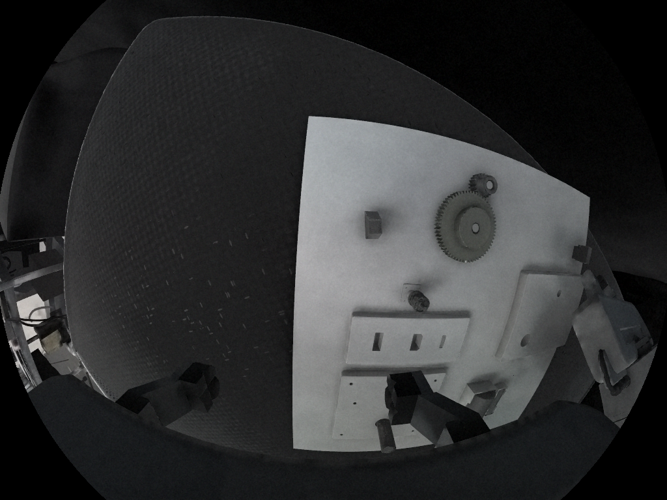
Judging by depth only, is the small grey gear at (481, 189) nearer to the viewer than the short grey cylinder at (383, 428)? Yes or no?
Yes.
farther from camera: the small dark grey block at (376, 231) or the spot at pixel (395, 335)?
Looks like the spot at pixel (395, 335).
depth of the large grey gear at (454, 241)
Close to 17.6 cm.
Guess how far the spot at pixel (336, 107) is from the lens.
Maybe 17.2 cm.
